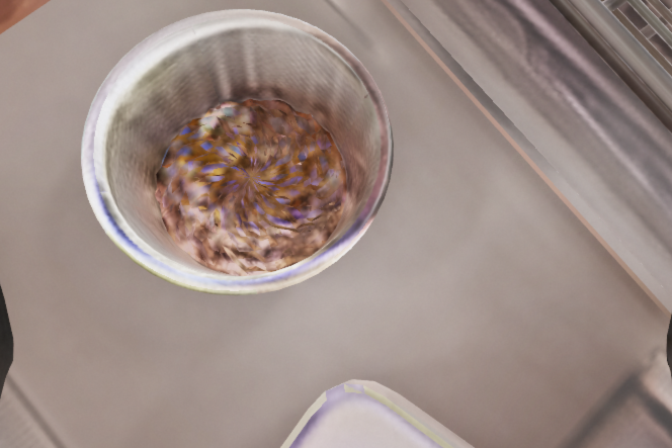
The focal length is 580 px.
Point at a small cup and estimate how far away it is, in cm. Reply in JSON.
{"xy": [191, 55], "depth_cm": 16.9}
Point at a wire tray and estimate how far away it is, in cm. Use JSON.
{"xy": [670, 87], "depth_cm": 15.9}
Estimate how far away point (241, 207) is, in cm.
17.9
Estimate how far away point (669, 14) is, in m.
0.192
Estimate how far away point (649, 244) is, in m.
0.195
